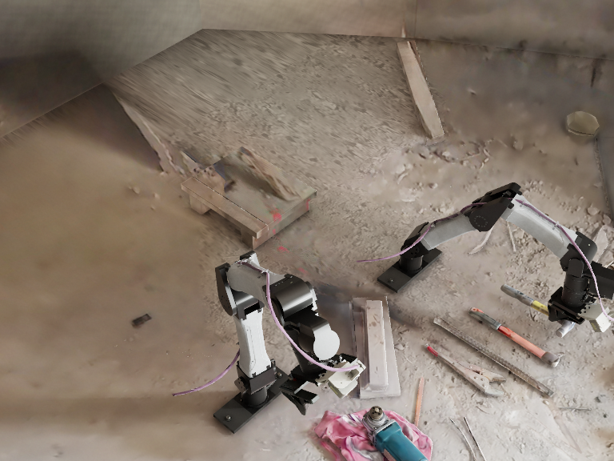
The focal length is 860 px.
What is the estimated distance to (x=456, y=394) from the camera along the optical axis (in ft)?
7.07

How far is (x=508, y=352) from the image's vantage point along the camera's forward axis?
2.25 meters

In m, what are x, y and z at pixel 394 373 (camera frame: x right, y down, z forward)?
(0.222, 0.362, 2.187)

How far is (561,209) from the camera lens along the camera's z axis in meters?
2.66

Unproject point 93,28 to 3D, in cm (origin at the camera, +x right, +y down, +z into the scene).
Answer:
(-75.8, -71.6, 307.6)

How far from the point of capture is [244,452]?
2.04m

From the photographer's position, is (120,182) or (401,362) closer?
(401,362)

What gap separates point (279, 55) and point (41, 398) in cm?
168.9

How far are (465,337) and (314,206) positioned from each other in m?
0.68

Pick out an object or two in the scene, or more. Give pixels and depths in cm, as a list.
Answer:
- wooden batten [409,49]: 329.4 cm
- plaster float [380,354]: 218.6 cm
- teal angle grinder [387,444]: 198.6 cm
- low wooden platform [272,208]: 254.9 cm

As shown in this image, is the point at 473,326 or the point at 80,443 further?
the point at 473,326

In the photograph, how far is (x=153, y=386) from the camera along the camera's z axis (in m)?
2.19

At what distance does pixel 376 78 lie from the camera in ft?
10.52

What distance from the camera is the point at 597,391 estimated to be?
2.15 metres

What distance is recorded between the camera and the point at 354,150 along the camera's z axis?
289.5 cm

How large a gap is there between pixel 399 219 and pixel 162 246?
71.8 cm

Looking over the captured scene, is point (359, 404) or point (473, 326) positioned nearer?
point (359, 404)

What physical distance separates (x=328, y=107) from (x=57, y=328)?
1262 mm
